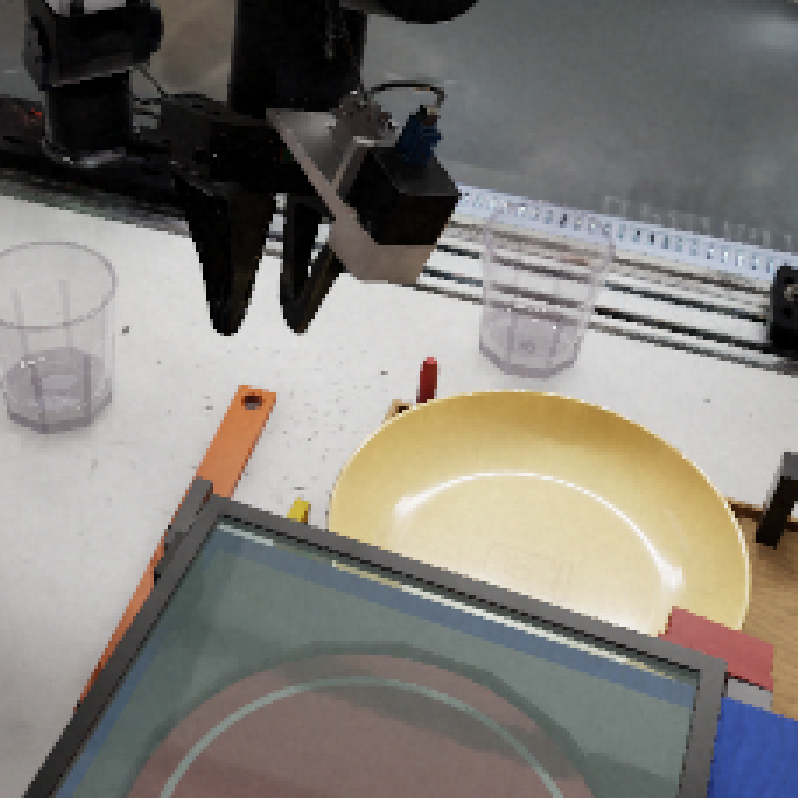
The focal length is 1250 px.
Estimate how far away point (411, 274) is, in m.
0.497
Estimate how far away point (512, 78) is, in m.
1.123
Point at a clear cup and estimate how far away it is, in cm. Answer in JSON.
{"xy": [519, 320], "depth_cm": 77.3}
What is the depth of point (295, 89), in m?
0.526
